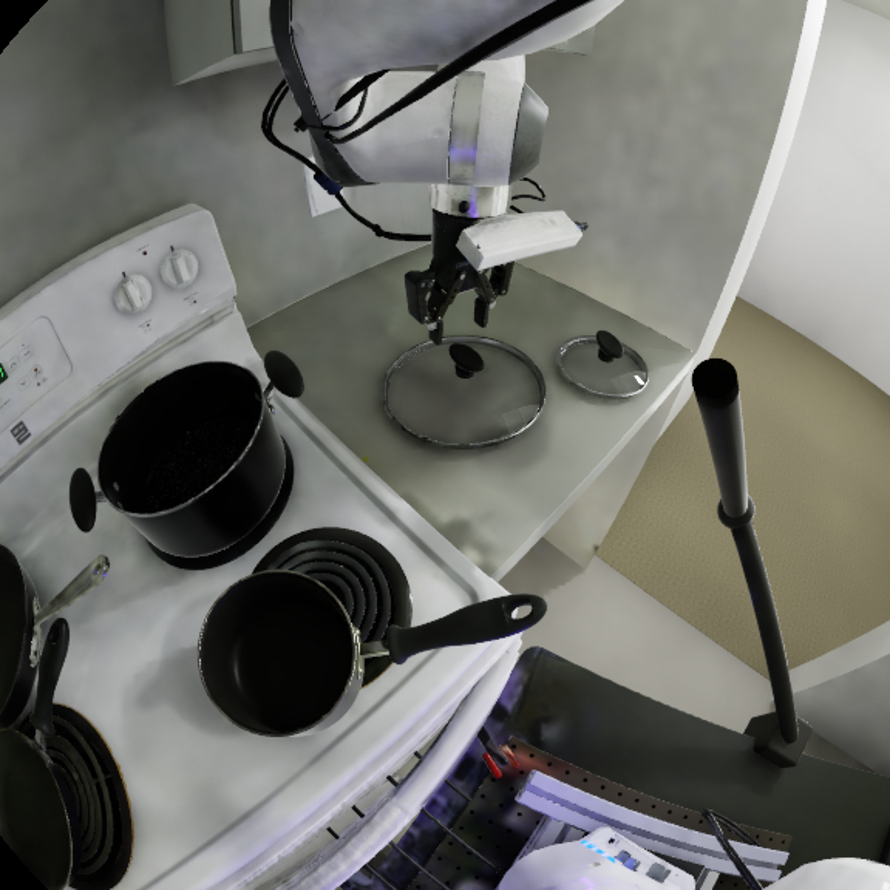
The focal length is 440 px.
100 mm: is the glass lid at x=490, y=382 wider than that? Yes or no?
yes
